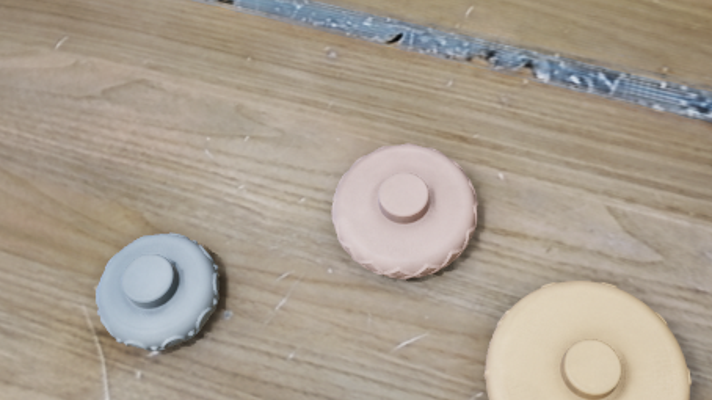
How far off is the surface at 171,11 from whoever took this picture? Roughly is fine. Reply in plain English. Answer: Looks like 49 centimetres.
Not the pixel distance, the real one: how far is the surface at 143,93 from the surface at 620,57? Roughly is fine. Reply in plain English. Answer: Roughly 28 centimetres in a straight line.
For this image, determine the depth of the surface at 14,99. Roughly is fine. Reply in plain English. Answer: About 46 centimetres.
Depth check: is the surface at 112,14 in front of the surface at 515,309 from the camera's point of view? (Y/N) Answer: N
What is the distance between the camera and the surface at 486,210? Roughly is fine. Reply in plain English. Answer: About 40 centimetres from the camera.
